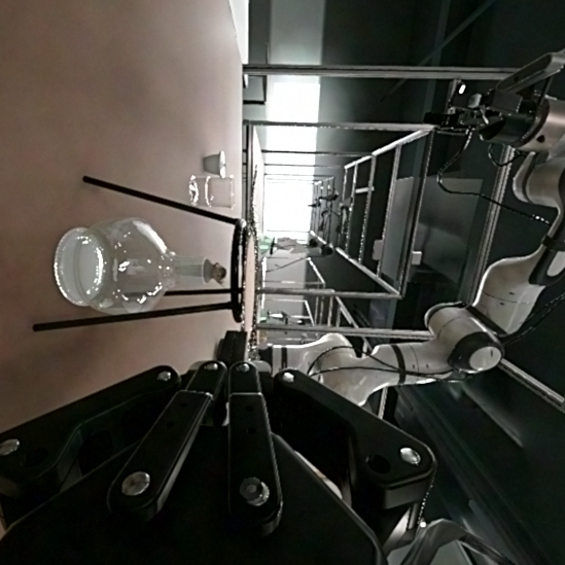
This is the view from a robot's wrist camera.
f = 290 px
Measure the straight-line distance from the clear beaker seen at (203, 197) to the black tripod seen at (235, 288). roughly 0.364 m
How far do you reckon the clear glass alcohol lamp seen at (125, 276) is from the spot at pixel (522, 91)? roughly 0.810 m
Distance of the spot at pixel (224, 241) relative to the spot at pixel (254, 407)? roughly 0.848 m
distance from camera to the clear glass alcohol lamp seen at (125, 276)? roughly 0.179 m
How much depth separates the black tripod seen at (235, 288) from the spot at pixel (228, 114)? roughly 0.719 m
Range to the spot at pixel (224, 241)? roughly 0.900 m
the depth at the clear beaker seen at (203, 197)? roughly 0.499 m
